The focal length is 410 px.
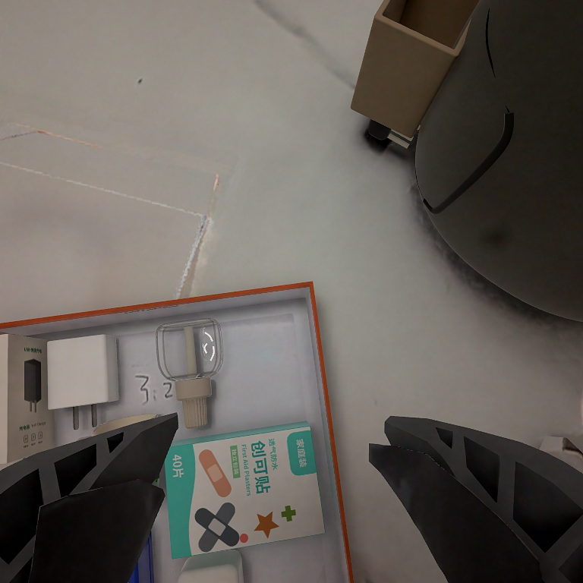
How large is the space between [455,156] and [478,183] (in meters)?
0.02

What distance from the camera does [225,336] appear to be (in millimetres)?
313

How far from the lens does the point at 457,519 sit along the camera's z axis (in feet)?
0.23

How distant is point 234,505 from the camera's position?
0.26 m

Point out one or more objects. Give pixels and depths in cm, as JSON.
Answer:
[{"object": "clear refill bottle", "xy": [193, 343], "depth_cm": 28.3}, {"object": "white charger", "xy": [84, 367], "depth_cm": 28.3}, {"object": "teal white bandage box", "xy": [283, 491], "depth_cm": 26.3}]

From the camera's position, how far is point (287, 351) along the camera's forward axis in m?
0.31

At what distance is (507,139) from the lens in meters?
0.20

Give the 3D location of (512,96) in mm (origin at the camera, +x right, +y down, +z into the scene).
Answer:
(104, -92, 191)

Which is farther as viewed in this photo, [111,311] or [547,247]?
[111,311]

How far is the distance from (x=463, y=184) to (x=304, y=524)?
9.21 inches

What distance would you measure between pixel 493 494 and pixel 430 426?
21 mm

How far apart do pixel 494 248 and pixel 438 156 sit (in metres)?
0.07

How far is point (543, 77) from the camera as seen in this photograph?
17.4 centimetres

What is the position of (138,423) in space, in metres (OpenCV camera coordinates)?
(-0.040, 0.035, 0.106)

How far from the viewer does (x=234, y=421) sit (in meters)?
0.30

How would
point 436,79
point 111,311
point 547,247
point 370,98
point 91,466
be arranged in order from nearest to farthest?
point 91,466
point 547,247
point 436,79
point 111,311
point 370,98

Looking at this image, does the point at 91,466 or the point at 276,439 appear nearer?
the point at 91,466

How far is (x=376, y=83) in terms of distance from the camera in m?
0.27
